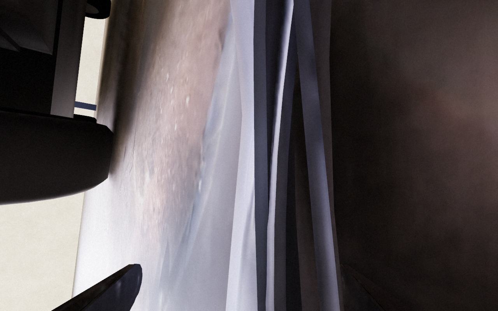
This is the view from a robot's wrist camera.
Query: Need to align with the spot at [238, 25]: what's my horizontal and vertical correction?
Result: Go 0.1 cm to the left and 7.8 cm up.
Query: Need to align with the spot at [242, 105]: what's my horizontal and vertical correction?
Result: Go 0.0 cm to the right and 4.6 cm up.
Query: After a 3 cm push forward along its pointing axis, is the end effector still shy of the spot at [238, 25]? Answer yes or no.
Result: Yes
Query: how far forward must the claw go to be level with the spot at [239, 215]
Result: About 2.4 cm, forward only.
